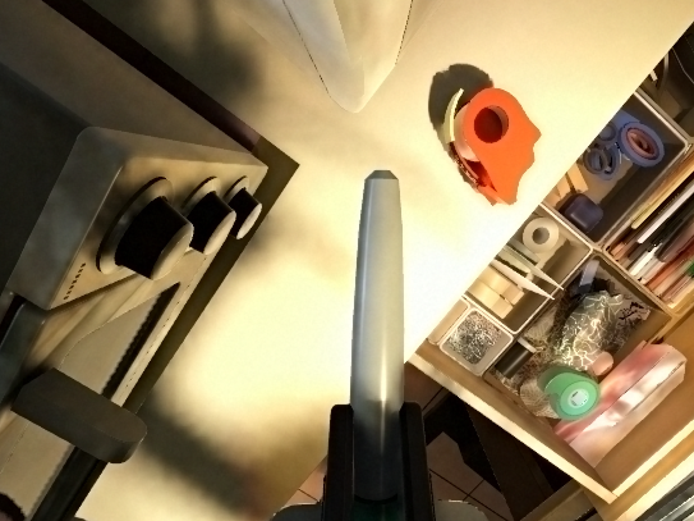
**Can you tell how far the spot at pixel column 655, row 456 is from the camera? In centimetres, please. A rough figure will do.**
51 centimetres

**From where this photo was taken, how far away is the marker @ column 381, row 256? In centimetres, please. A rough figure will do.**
11 centimetres

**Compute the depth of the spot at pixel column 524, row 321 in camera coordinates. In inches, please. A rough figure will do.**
22 inches

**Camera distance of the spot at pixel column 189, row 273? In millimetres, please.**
334 millimetres

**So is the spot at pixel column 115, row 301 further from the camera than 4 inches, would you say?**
Yep

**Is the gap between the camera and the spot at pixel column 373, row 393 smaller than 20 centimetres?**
Yep

